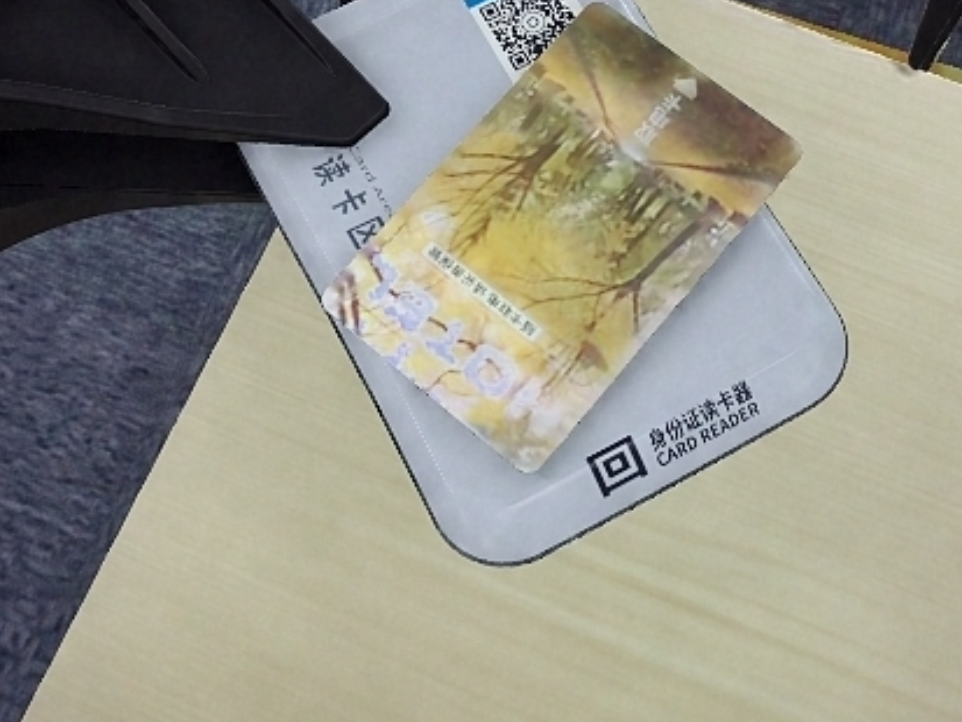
* **the card at 611,220 size along longest axis:** 8.5 centimeters
* **breadth of the card at 611,220:** 5.4 centimeters
* **estimated depth of the card at 611,220:** 21.9 centimeters
